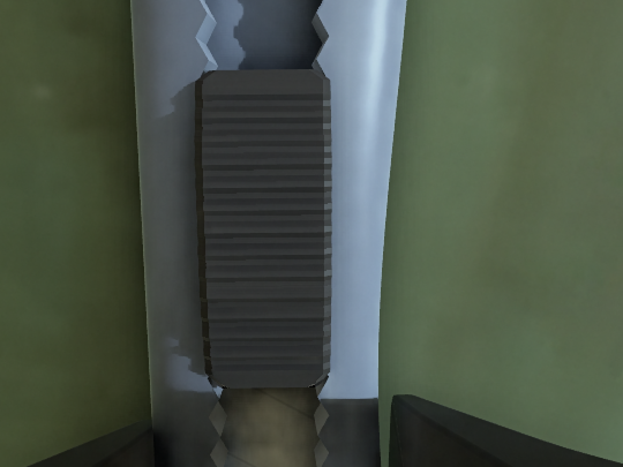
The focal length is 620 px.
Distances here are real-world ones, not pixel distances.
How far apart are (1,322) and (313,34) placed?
0.06 metres

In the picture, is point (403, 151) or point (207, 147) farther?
point (403, 151)

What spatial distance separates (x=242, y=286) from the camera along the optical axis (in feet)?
0.20

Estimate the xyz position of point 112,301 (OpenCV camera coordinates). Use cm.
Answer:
(-2.9, 1.0, 8.9)

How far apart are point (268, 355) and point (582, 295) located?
51mm

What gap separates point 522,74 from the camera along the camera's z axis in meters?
0.09

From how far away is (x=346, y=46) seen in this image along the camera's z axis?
6.1cm

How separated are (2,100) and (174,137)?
1.46 inches

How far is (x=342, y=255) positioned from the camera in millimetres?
65

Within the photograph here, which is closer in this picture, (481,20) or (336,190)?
(336,190)

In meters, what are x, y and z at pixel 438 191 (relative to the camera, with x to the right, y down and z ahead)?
(0.018, -0.006, 0.087)

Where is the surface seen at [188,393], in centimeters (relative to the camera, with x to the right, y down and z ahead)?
(-1.3, 1.7, 6.7)

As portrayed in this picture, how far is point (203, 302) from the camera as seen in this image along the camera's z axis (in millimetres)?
62

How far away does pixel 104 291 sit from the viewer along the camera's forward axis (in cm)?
8.9

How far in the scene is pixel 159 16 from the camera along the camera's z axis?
60 mm

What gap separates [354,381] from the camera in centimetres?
6.8

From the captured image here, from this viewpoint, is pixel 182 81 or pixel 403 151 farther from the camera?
pixel 403 151

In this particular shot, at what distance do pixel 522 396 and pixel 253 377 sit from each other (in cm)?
4.7

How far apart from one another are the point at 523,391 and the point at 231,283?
0.176 feet

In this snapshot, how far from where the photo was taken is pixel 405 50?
8.4 cm

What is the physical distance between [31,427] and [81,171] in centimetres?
3.9
